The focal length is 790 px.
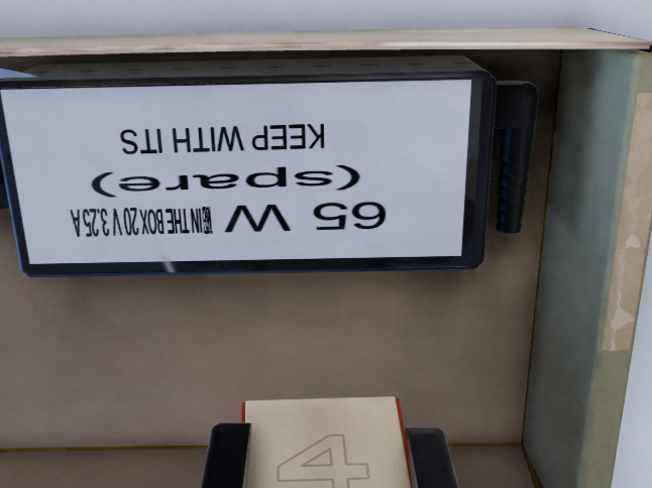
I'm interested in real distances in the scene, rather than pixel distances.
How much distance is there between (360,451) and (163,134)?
80 millimetres

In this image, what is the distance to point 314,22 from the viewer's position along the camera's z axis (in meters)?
0.194

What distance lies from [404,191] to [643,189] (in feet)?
0.160

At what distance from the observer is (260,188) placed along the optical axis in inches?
6.88

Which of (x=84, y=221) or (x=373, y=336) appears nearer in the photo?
(x=84, y=221)

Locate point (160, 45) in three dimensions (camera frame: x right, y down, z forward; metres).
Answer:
(-0.032, -0.038, 0.155)

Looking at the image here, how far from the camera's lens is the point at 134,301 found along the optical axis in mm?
215

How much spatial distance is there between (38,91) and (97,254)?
0.123 feet

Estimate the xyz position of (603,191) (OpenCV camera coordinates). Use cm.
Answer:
(5.9, -1.1, 17.0)

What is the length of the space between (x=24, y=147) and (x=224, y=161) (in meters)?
0.043

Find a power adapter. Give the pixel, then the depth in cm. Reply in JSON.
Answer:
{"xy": [361, 154], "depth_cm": 17.3}

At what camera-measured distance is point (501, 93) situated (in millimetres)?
177

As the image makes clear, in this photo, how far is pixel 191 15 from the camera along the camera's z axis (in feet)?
0.632

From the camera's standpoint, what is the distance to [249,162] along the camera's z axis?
0.173 metres

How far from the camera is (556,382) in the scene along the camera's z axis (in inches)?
7.92

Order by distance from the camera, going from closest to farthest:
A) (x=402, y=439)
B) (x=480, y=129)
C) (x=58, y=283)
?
(x=402, y=439), (x=480, y=129), (x=58, y=283)

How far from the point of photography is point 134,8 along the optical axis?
0.192 meters

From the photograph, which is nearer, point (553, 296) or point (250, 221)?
point (250, 221)
